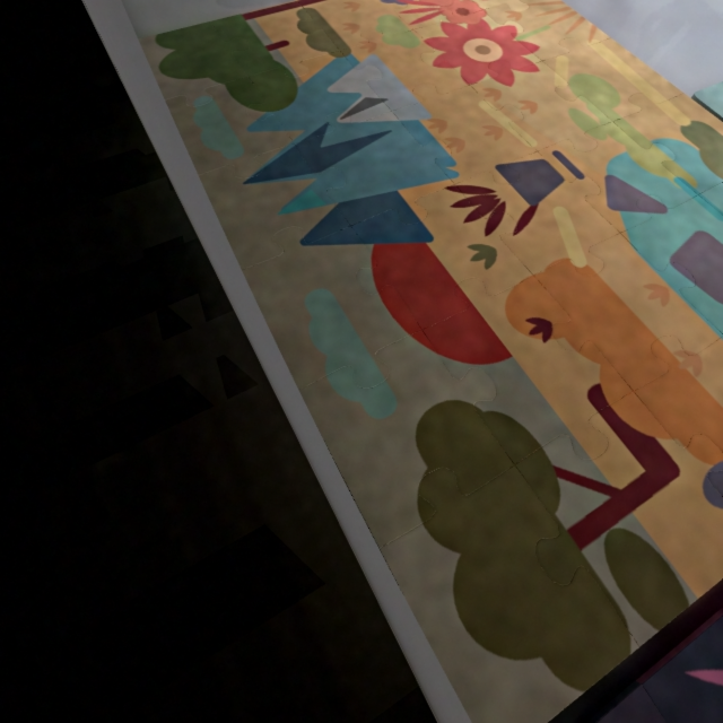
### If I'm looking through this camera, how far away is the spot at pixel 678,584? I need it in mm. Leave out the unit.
106

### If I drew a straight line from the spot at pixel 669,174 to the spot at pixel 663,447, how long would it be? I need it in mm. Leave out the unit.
124

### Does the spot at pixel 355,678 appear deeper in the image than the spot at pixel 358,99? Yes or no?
No.

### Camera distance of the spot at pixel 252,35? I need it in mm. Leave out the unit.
201

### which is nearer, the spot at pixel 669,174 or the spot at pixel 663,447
spot at pixel 663,447

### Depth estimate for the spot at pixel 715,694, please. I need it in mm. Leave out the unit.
96

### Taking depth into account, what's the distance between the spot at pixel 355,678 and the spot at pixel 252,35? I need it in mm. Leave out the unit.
279

